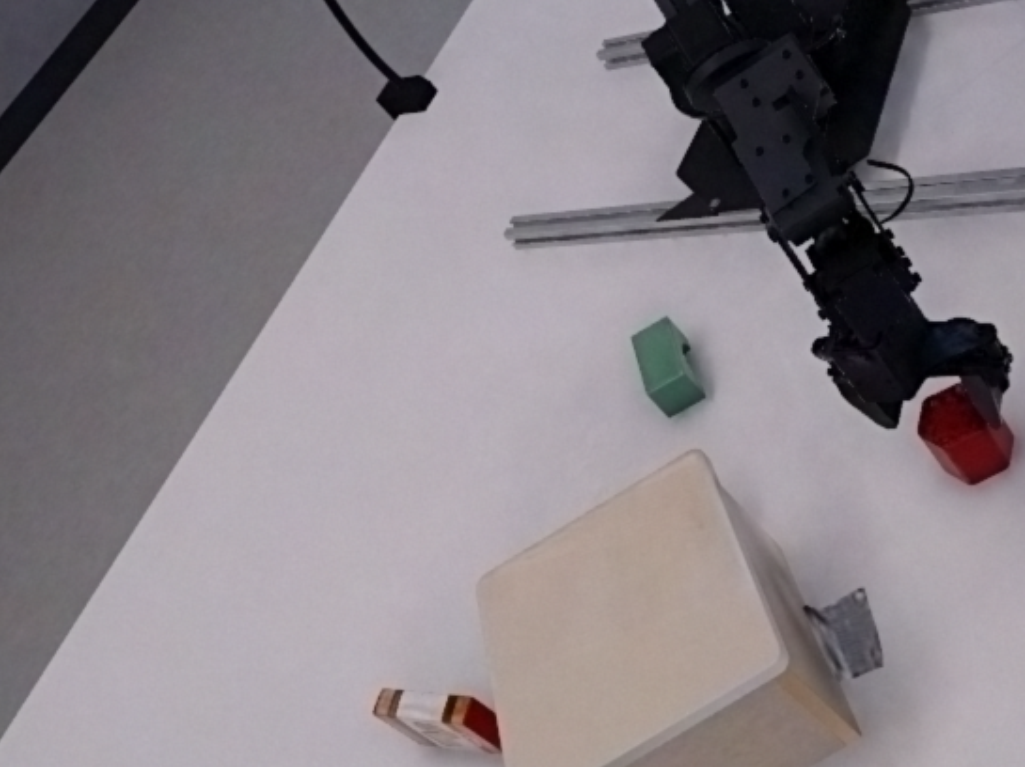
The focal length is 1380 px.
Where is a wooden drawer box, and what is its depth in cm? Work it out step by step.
Pixel: (664, 626)
Edges: (502, 752), (795, 582)
Size in the image = √((795 - 502)² + (752 - 582)²) = 339 px
Real size ≈ 18.3 cm
Depth = focal length × real size / size in the image = 1380 × 18.3 / 339 = 74.5 cm
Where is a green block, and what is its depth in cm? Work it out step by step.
Pixel: (666, 373)
Edges: (653, 323), (681, 411)
Size in the image = √((681 - 653)² + (411 - 323)²) = 92 px
Real size ≈ 6.6 cm
Depth = focal length × real size / size in the image = 1380 × 6.6 / 92 = 99.0 cm
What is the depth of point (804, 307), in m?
0.924
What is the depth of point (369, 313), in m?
1.202
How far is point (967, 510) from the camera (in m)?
0.757
